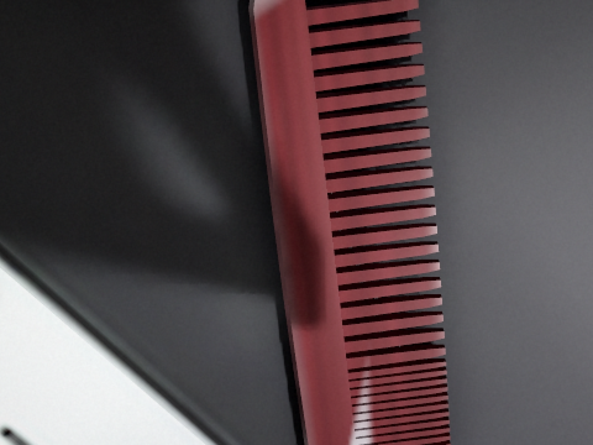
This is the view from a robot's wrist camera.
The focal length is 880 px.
- For this image, determine the depth of the red comb at (340,393).
- Roughly 14.0 centimeters
- What's the distance to the spot at (51,43) from the camera position?
- Roughly 12.1 centimeters
- What depth would a depth sensor at the camera report for the spot at (295,424)?
- Roughly 14.7 centimeters
- What is the distance between the camera and the spot at (505,427)?
- Roughly 14.8 centimeters
- So how far is the spot at (43,247) from the spot at (505,427)?
- Roughly 8.1 centimeters
- Where along the depth axis is the spot at (43,247), counting from the camera?
- Roughly 13.3 centimeters
